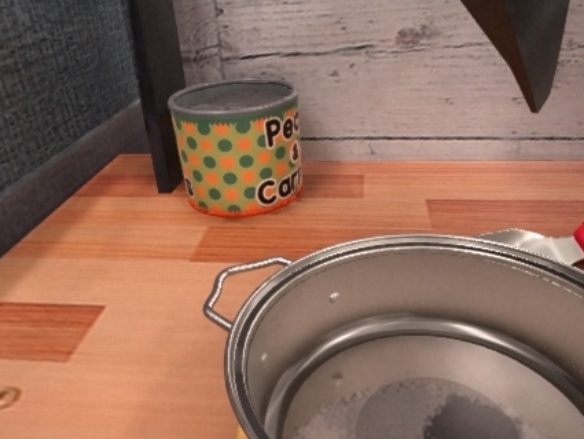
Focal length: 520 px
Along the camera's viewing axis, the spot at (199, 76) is 316mm out.
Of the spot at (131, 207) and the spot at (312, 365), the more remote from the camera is the spot at (131, 207).
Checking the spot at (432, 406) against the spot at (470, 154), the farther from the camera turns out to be the spot at (470, 154).
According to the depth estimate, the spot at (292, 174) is 273mm from the camera.
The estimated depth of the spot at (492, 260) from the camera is 158mm.
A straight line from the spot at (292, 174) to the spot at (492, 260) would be 136mm long.
